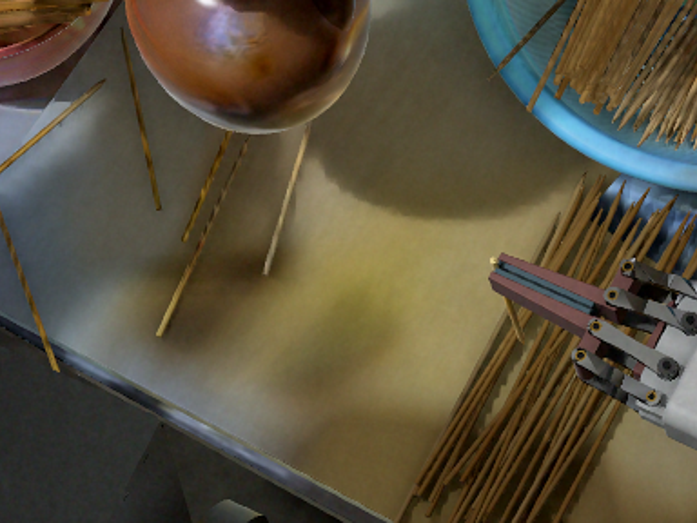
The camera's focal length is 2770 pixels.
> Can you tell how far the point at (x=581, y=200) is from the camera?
The depth is 1.76 m.
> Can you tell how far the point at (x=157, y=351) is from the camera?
The depth is 1.73 m.
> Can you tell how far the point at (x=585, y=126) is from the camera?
The depth is 1.67 m.
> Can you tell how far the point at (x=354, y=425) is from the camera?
The depth is 1.71 m.
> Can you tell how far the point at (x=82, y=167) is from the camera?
The depth is 1.78 m.
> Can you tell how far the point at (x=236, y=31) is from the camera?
The depth is 1.53 m.
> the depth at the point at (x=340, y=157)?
Its depth is about 1.78 m.
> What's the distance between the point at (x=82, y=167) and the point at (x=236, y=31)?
Roughly 0.28 m in a straight line.
